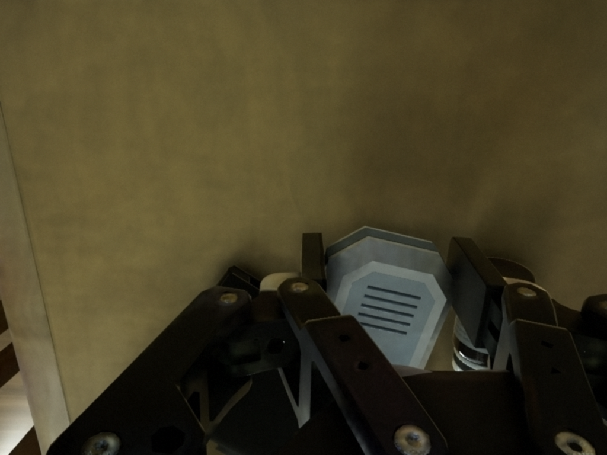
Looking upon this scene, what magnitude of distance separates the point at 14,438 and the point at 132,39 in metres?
1.48

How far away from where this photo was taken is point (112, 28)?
16.1cm

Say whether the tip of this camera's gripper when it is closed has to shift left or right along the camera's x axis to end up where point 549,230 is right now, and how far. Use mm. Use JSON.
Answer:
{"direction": "right", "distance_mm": 70}

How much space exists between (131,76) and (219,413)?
0.395 ft

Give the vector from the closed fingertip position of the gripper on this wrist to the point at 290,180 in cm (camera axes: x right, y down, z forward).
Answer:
(-3.4, -2.8, 1.1)

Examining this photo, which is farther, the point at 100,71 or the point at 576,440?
the point at 100,71

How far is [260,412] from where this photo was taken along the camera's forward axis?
20.5 cm

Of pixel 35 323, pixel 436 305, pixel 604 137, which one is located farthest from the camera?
pixel 35 323

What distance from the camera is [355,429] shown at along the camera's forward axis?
0.253 ft

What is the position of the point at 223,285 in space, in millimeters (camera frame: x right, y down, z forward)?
(-32, 23, 186)

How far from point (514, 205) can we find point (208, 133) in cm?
12.2

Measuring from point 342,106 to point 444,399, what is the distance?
11.3cm

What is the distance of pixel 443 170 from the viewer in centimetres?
17.9

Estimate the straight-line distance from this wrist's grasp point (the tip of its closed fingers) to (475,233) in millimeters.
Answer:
46

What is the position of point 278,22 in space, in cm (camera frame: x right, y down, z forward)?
(-0.8, -7.0, 16.0)

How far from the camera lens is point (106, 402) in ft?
0.27

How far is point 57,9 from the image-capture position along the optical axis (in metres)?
0.16

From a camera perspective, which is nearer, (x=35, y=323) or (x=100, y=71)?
(x=100, y=71)

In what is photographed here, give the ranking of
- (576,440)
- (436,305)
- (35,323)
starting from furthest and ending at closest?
(35,323), (436,305), (576,440)

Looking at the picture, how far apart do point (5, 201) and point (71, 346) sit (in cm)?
7.1

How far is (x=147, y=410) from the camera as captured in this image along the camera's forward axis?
0.08m

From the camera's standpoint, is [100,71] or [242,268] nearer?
[100,71]

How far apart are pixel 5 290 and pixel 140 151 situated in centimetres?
9.2

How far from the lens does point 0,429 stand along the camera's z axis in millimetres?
1268

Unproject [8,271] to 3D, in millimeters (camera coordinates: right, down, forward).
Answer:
(-125, 18, 198)

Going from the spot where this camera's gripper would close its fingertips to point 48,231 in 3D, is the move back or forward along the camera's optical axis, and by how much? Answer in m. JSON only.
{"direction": "forward", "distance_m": 0.021}

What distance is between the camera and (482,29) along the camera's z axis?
16.0 centimetres
